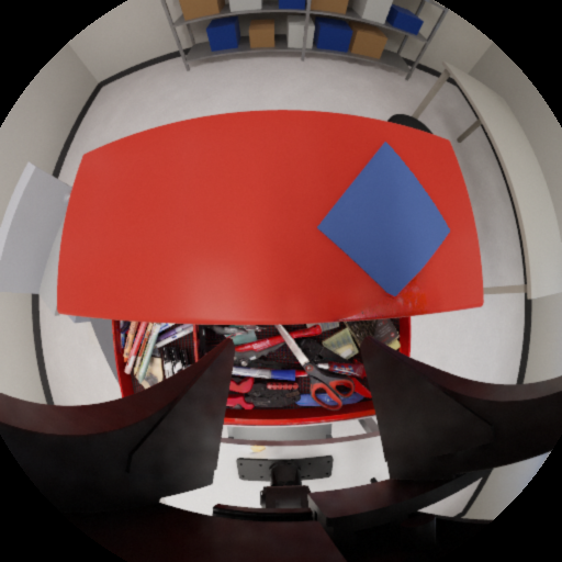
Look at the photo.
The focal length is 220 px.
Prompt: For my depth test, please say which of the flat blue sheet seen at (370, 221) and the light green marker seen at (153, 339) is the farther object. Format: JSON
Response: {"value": "light green marker"}

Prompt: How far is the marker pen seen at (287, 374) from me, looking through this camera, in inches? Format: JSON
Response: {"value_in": 12.7}

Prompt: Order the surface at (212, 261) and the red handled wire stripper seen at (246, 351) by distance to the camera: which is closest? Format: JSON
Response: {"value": "surface at (212, 261)"}

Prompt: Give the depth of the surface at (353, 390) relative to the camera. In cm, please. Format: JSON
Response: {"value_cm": 32.7}

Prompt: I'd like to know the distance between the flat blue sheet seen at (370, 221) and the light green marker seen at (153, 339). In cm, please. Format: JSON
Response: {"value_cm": 33.5}

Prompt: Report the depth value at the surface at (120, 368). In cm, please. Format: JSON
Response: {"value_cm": 28.1}

